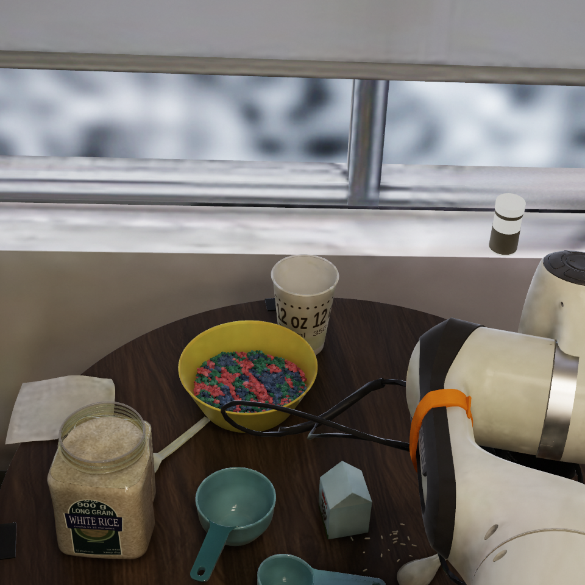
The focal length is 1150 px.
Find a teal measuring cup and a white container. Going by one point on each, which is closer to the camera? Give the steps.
Teal measuring cup: at (228, 510), depth ≈ 136.1 cm
White container: at (294, 291), depth ≈ 159.2 cm
Compare the depths: 136.1 < 159.2
Answer: teal measuring cup
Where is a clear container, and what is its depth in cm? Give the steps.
Position in the image: (117, 457)
Opposite edges: (101, 401), (101, 558)
Span in the image = 558 - 401 = 157 px
Actual span ≈ 17.5 cm
Depth = focal length · actual span / span in the image = 1150 · 17.5 / 157 = 128.2 cm
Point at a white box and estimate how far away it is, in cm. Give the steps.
Position in the image: (345, 501)
Opposite edges: (334, 466), (353, 534)
Span in the image = √((353 - 334)² + (534 - 466)²) = 71 px
Actual span ≈ 8.4 cm
Depth = focal length · actual span / span in the image = 1150 · 8.4 / 71 = 136.1 cm
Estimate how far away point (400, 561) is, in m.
1.330
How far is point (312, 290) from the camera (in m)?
1.594
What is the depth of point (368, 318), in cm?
166.0
